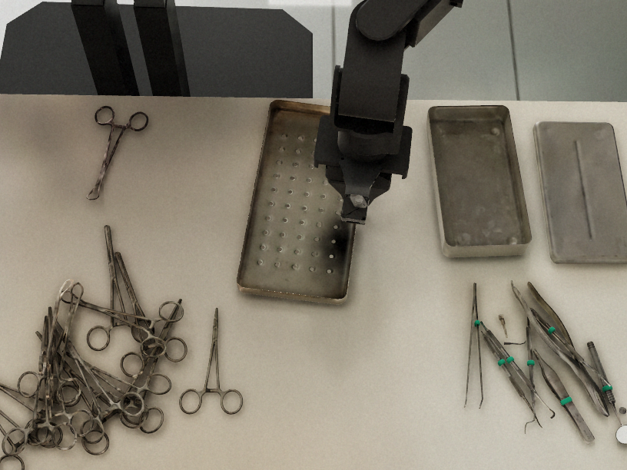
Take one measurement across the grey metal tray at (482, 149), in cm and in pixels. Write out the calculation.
True span ≈ 10.8 cm
Edge pixels: (434, 186), (520, 174)
Span in pixels = √((520 - 434)² + (186 - 174)²) = 87 px
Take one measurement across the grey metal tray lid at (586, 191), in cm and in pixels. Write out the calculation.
True span ≈ 10.6 cm
Edge pixels: (541, 198), (624, 187)
Span in pixels = √((624 - 541)² + (198 - 187)²) = 84 px
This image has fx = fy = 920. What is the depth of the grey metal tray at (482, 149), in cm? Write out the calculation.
Depth = focal length · true span / span in pixels = 920 · 10.8 / 87 = 114.2 cm
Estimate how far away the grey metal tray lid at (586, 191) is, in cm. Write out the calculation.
Depth = focal length · true span / span in pixels = 920 · 10.6 / 84 = 116.1 cm
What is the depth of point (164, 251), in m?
1.05
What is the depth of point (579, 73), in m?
2.21
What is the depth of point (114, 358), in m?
0.99
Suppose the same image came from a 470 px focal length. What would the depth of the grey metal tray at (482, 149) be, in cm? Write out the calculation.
Depth = focal length · true span / span in pixels = 470 · 10.8 / 87 = 58.3 cm
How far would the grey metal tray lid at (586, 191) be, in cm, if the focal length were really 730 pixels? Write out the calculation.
Depth = focal length · true span / span in pixels = 730 · 10.6 / 84 = 92.1 cm
